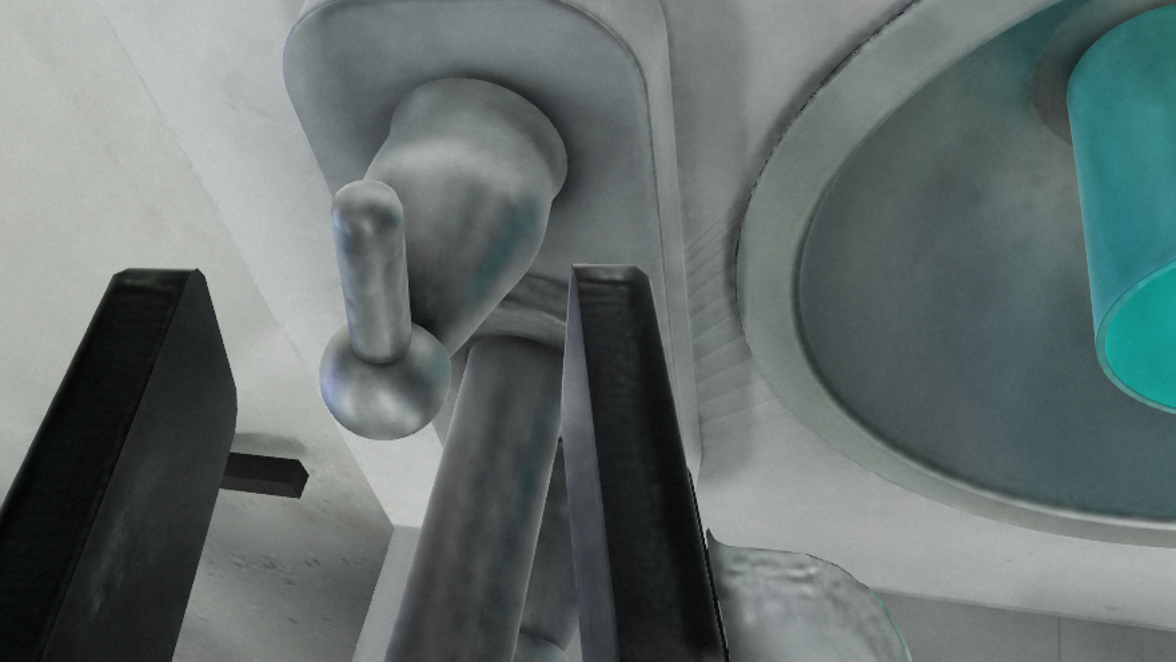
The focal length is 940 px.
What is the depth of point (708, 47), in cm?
14.3
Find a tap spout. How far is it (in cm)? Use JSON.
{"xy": [479, 569], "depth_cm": 14.3}
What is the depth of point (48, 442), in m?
0.067
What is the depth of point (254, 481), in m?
1.240
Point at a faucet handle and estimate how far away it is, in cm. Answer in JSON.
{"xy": [453, 171], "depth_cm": 12.6}
